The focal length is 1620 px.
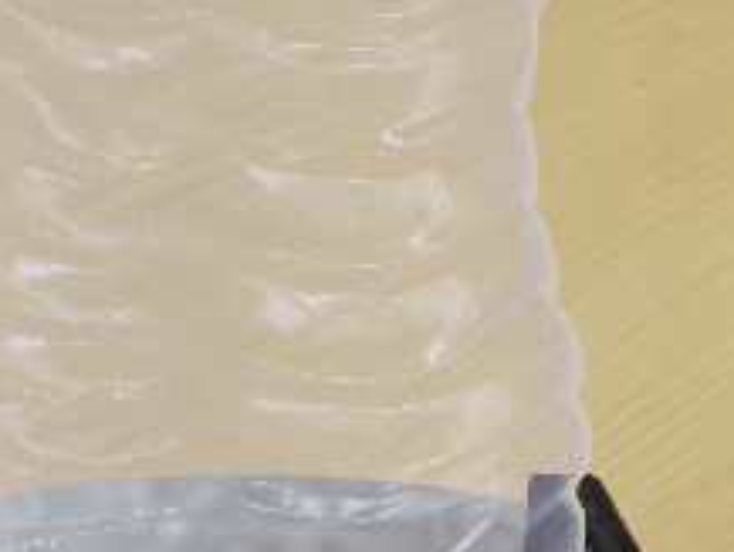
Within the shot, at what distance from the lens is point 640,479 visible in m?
0.429

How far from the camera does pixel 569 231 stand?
0.399 m

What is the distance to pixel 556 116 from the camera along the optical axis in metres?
0.392

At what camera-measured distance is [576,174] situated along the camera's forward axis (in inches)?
15.74
